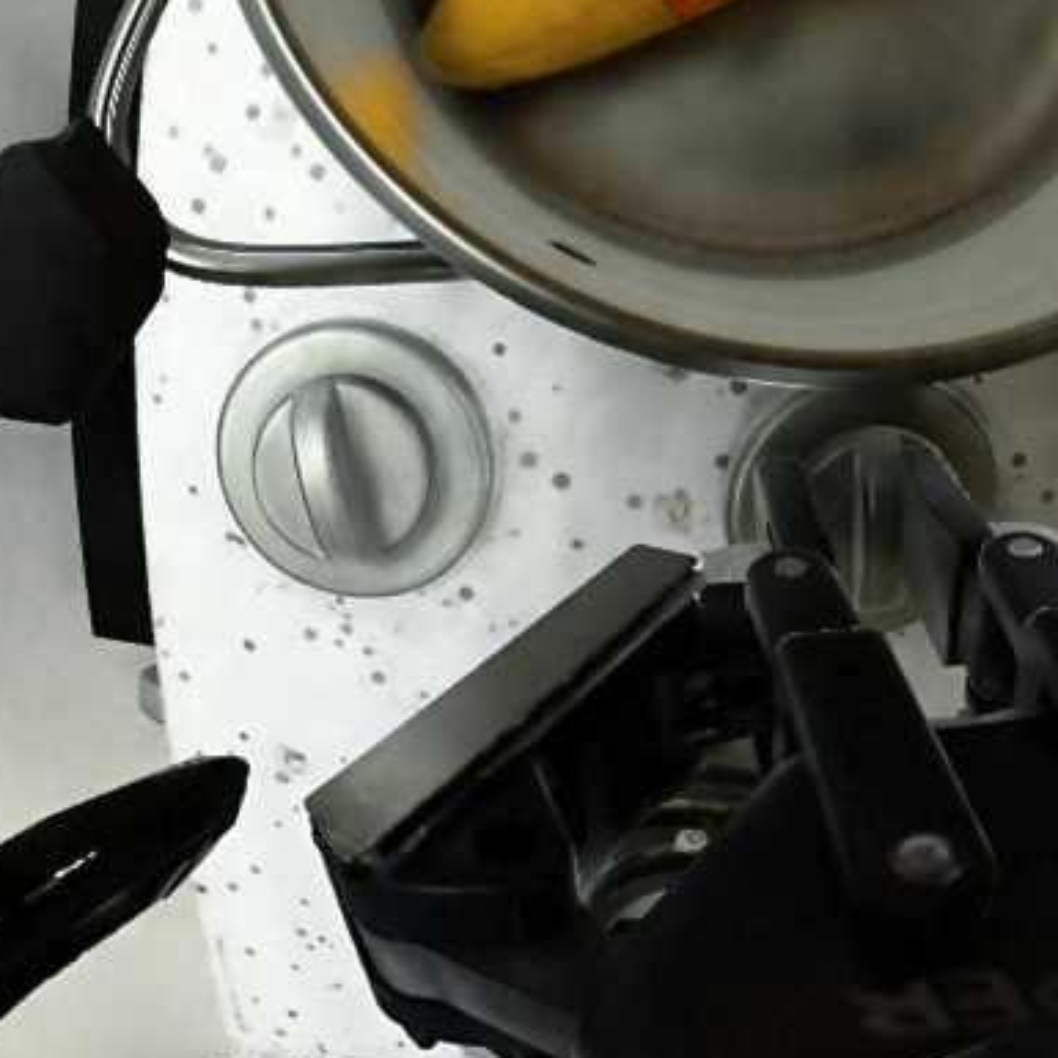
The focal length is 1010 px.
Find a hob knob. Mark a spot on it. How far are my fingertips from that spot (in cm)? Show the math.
Where the fingertips would meet: at (845, 498), depth ≈ 17.4 cm
Hob knob: at (369, 457), depth ≈ 17.0 cm
Ahead = object depth − fingertip depth = 17.0 − 17.4 = -0.4 cm
Right of the fingertips ≈ -8.3 cm
Down from the fingertips ≈ -0.7 cm
Distance = √(ahead² + right² + down²) = √((-0.4)² + (-8.3)² + (-0.7)²) = 8.3 cm
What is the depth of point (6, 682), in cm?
81.9
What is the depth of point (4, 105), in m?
0.687
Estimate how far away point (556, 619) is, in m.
0.111
